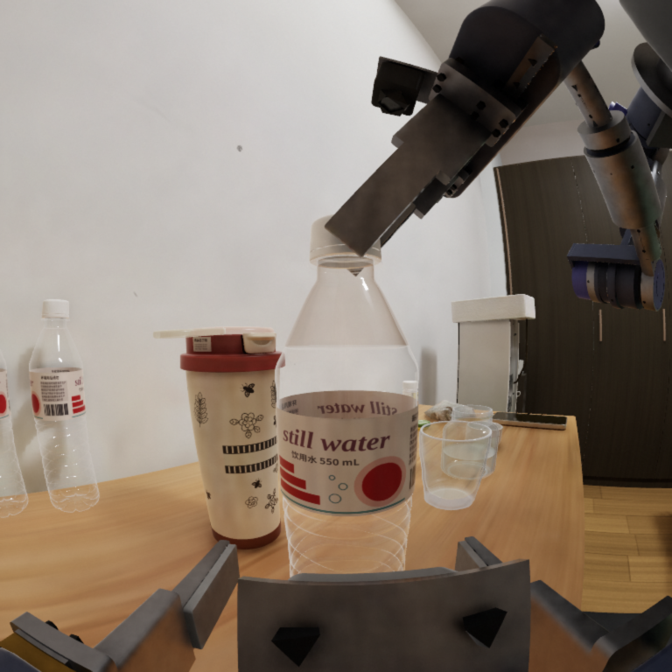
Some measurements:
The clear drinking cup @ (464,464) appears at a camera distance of 11.3 inches.
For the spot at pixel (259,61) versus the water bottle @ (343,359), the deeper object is the spot at pixel (259,61).
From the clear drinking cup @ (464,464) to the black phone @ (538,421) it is 15.3 inches.
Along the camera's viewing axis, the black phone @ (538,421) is 21.8 inches out.
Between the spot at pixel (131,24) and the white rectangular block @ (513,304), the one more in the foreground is the spot at pixel (131,24).
